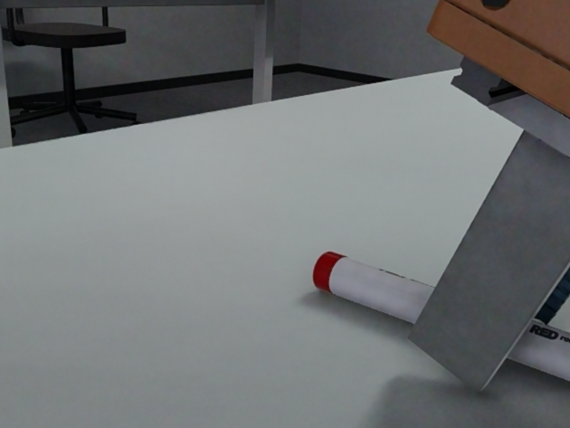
How far into the scene is the white marker located at <385, 292>, counting from the camera?

Around 8.6 inches.

The surface at <457, 402> and the white marker located at <385, 292>: distance?

Around 1.8 inches.

Say which is more distant from the camera: the surface at <422, 260> or the surface at <318, 94>.

The surface at <318, 94>.

So how far away from us is the surface at <457, 213> in this picture?

Around 12.7 inches.

